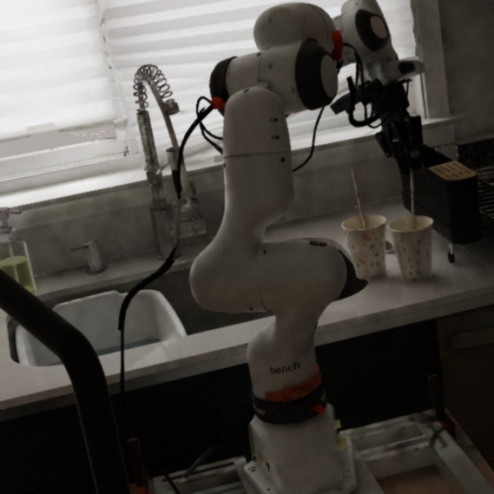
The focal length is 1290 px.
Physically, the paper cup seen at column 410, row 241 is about 0.13 m in length.
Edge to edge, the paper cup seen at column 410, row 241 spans 0.07 m.
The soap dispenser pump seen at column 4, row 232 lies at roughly 2.67 m from the camera.
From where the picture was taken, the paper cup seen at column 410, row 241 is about 2.47 m away.
